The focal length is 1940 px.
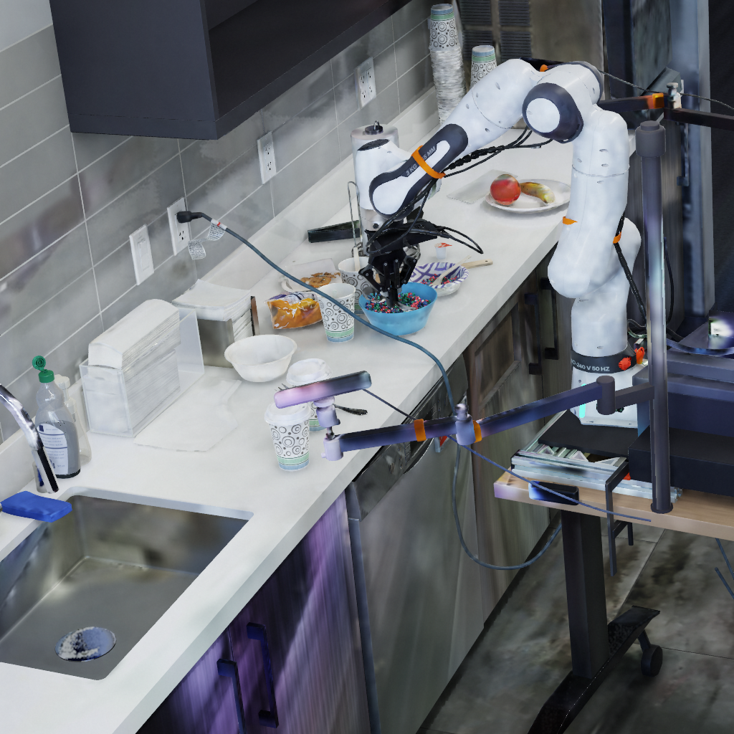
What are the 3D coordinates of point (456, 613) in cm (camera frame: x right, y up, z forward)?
(20.3, -56.1, 440.2)

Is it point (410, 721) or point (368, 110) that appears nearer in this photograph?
point (410, 721)

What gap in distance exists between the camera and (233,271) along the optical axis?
177.57 inches

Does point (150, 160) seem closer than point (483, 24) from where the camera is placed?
Yes

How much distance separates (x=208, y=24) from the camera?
4292mm

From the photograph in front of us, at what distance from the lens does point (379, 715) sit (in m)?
4.040

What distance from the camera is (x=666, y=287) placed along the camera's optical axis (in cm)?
584.8

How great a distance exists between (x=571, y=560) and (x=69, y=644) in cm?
113.2

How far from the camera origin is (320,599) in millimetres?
3731

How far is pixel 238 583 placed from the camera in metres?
3.397

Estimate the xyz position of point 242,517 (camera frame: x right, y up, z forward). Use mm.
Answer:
(-233, -282, 3639)

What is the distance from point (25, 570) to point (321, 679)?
2.002 feet

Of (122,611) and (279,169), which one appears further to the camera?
(279,169)

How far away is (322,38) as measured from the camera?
4.162m

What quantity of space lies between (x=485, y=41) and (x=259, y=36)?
131.2 cm

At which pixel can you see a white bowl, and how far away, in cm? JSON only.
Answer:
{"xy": [254, 358], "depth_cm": 420.5}

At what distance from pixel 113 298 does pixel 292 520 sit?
761 millimetres

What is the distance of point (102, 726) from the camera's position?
3045mm

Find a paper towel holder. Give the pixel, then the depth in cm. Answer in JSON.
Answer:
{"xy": [155, 372], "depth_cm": 399.9}
